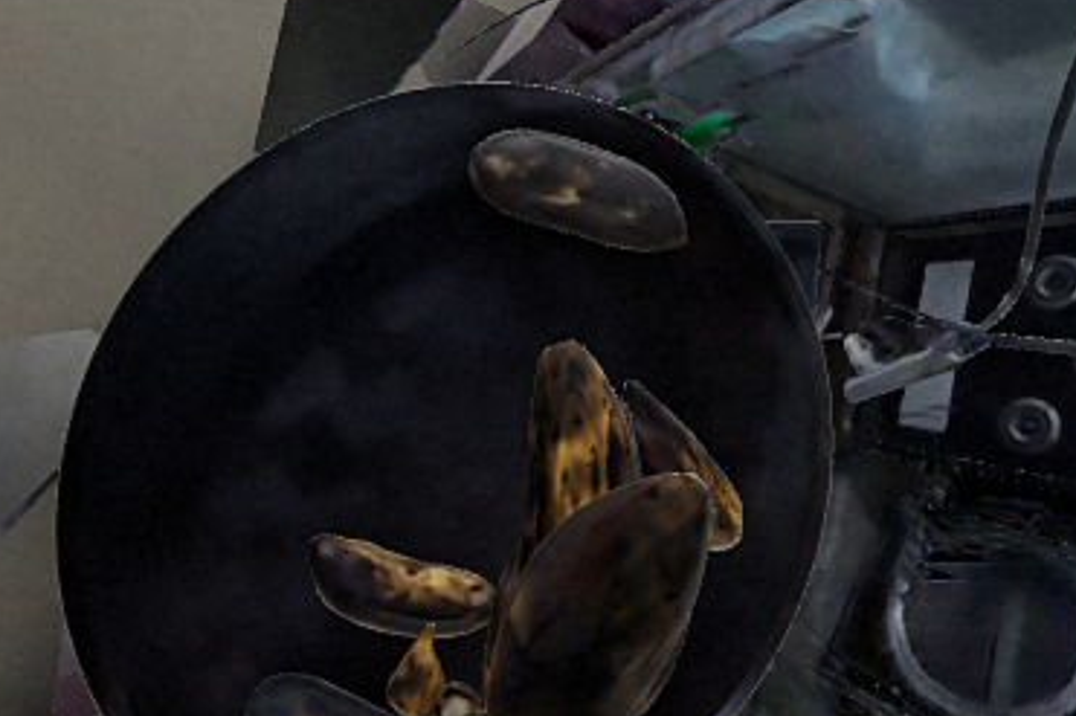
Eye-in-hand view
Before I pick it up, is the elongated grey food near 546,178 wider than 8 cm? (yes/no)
no
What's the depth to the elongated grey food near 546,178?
23.5 cm
